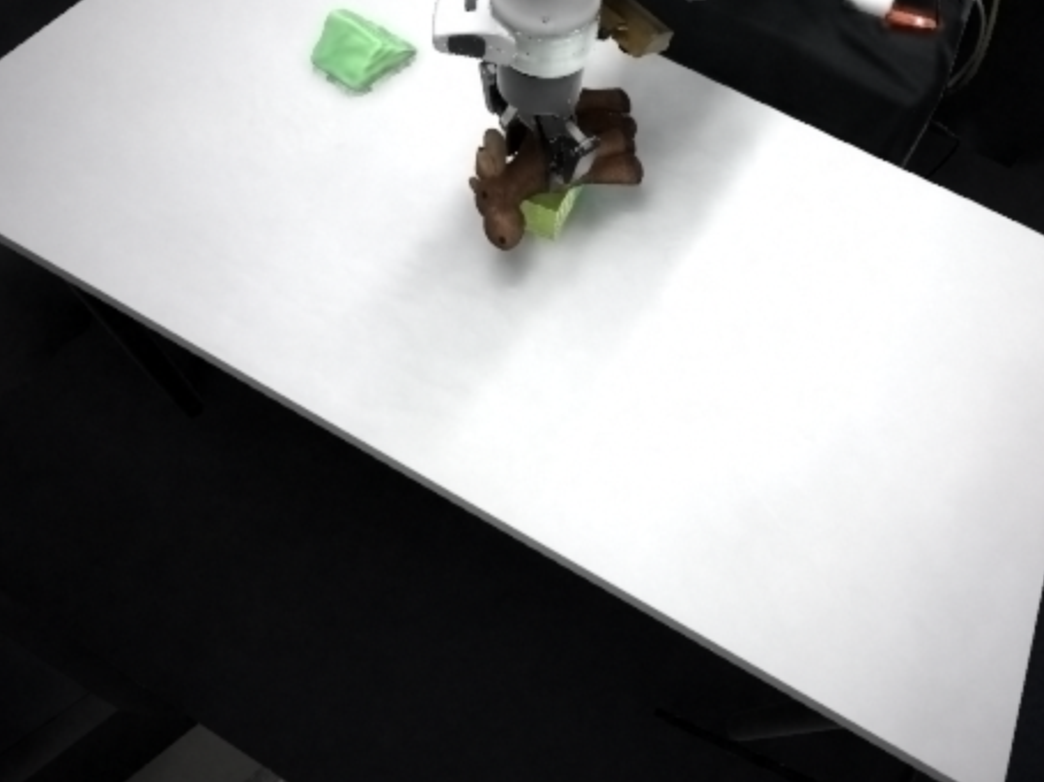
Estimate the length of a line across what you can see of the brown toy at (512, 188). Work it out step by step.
True size ≈ 7.1 cm
Endpoints: (473, 192), (544, 185)
Size in the image = √((544 − 473)² + (192 − 185)²) = 71 px
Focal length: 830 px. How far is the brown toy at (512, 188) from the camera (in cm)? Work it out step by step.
Distance = focal length × true size ÷ size in the image = 830 × 7.1 ÷ 71 = 83.0 cm
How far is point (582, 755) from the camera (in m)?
1.304
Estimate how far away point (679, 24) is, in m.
1.094
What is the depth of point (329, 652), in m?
1.328
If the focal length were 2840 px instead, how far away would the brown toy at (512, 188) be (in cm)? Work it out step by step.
Distance = focal length × true size ÷ size in the image = 2840 × 7.1 ÷ 71 = 284.0 cm
